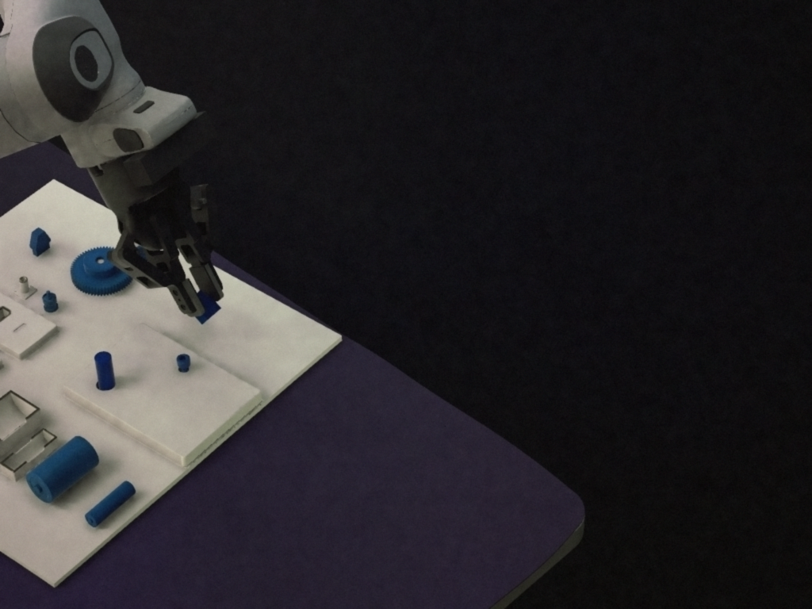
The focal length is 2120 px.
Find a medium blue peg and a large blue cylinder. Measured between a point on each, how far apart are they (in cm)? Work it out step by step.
Medium blue peg: pixel (105, 359), depth ~ 192.8 cm
Large blue cylinder: pixel (63, 476), depth ~ 185.5 cm
Gap in the image plane ~ 10.3 cm
Depth gap = 192.8 - 185.5 = 7.3 cm
Distance = sqrt(gap in the image plane**2 + depth gap**2) = sqrt(10.3**2 + 7.3**2) = 12.6 cm
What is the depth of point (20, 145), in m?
1.83
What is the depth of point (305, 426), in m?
1.94
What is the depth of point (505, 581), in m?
1.80
